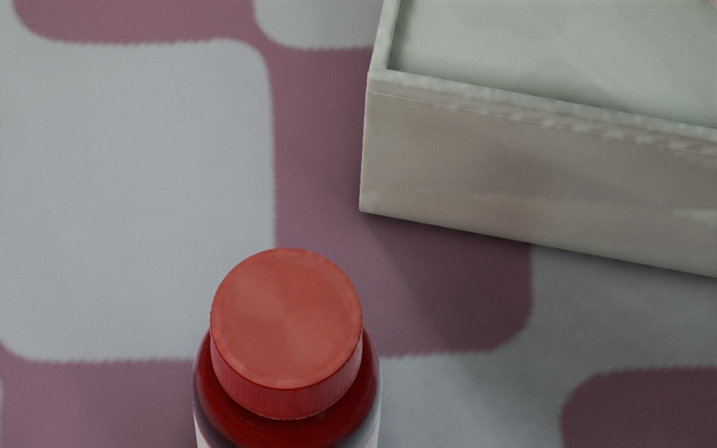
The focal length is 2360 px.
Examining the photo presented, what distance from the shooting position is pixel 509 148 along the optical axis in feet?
1.818

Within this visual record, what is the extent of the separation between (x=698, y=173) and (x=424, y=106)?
0.215 ft

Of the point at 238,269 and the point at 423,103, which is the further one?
the point at 423,103

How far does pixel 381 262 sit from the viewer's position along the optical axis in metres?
0.600

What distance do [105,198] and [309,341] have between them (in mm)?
137

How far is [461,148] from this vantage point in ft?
1.834

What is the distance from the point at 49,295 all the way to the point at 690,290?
16.2 cm

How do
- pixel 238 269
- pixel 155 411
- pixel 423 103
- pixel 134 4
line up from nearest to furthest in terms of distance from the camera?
pixel 238 269 → pixel 423 103 → pixel 155 411 → pixel 134 4

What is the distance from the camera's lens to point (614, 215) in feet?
1.893

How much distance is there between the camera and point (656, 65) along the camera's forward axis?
54.7cm

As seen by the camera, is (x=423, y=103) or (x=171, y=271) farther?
(x=171, y=271)

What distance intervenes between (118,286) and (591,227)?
0.119m

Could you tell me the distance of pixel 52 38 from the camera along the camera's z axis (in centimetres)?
62.3

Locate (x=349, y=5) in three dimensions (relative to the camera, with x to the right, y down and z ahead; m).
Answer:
(-0.002, -0.058, 0.629)

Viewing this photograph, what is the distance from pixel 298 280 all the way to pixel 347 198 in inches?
4.72

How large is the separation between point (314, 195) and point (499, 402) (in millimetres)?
72

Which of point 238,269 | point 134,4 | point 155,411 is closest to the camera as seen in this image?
point 238,269

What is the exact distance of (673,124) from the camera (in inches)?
20.93

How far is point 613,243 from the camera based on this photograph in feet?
1.942

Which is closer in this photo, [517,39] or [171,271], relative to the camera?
[517,39]

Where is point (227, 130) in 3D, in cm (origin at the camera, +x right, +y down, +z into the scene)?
(-3.4, -2.4, 61.3)

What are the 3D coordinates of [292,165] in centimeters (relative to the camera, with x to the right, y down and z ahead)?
(-1.7, -1.5, 61.0)

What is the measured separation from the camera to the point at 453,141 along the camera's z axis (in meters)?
0.556
